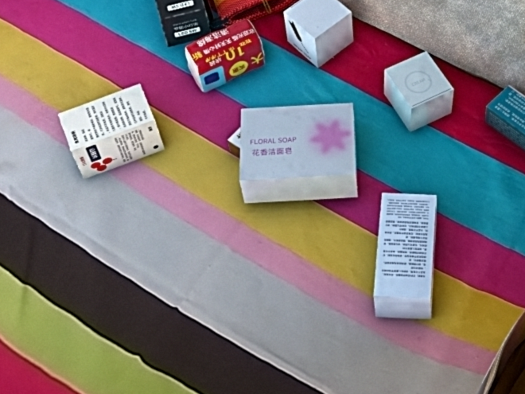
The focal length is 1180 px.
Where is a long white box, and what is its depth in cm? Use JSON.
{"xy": [403, 284], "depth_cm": 84.1}
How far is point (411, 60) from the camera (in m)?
0.960
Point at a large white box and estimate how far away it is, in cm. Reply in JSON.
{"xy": [325, 137], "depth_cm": 90.1}
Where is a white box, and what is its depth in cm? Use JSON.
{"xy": [108, 133], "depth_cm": 91.6}
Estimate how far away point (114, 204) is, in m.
0.926
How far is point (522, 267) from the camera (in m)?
0.884
